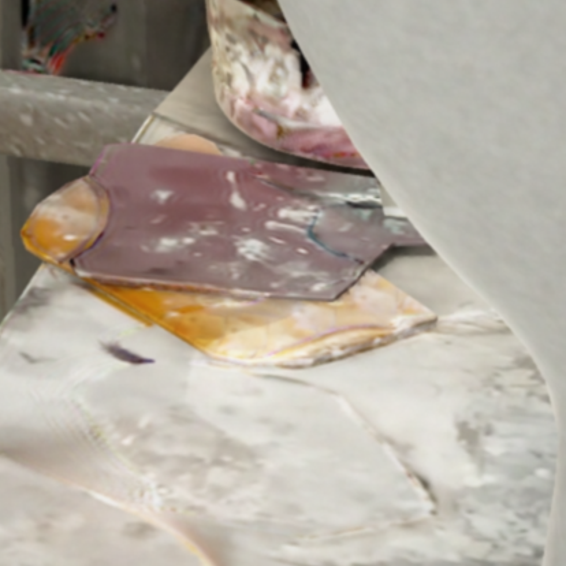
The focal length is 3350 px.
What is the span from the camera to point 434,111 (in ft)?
2.171

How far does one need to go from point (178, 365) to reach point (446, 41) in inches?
25.54

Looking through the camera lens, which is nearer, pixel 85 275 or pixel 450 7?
pixel 450 7

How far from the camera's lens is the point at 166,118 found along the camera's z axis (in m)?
1.464

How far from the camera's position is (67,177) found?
5.545 ft

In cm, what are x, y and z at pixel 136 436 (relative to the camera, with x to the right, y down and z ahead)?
(-5.4, 5.7, 123.7)

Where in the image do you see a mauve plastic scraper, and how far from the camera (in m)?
(263, 254), 1.344 m

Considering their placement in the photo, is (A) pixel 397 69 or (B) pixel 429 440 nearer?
(A) pixel 397 69

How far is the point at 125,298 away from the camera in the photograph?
1318 mm

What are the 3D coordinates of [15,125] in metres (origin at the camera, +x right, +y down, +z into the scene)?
(-0.131, -0.077, 1.640)

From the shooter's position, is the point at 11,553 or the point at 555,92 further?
the point at 11,553

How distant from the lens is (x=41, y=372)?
127.6cm

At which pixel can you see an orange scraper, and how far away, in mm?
(84, 204), 1384 mm

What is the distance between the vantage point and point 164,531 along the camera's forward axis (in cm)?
118.5

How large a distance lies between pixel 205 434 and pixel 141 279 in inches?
4.19

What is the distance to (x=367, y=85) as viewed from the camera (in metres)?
0.672

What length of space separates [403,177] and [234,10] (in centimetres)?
72.5

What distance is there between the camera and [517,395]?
1.267 meters

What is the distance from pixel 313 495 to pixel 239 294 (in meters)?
0.138
